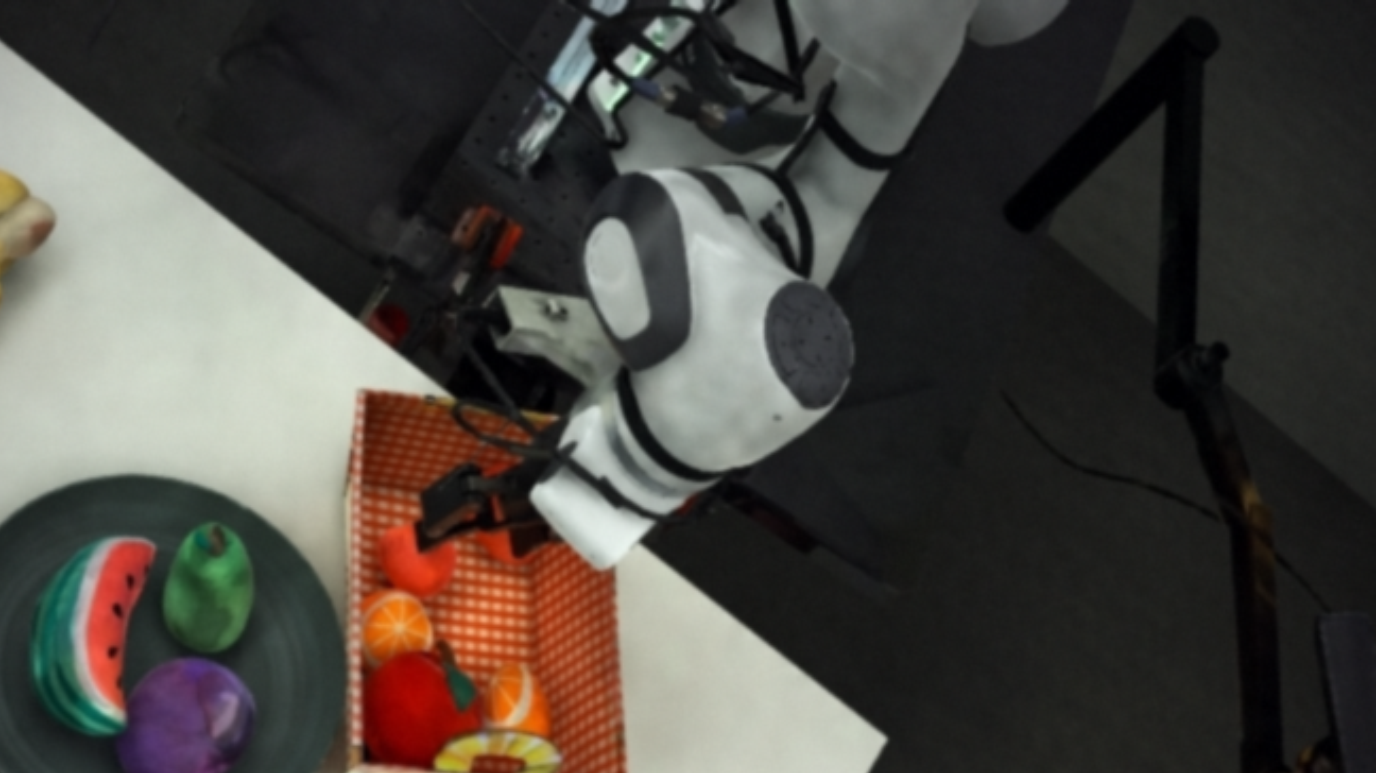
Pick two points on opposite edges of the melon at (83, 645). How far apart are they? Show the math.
Real size ≈ 12.0 cm
Opposite edges: (70, 728), (100, 539)
Apparent size = √((100 − 70)² + (728 − 539)²) = 191 px
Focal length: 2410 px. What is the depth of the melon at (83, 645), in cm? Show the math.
Distance from the camera = focal length × real size / apparent size = 2410 × 12.0 / 191 = 151.4 cm
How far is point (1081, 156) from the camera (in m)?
1.93
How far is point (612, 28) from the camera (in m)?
1.39
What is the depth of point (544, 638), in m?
1.64
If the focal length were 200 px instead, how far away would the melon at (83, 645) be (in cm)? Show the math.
Distance from the camera = focal length × real size / apparent size = 200 × 12.0 / 191 = 12.6 cm
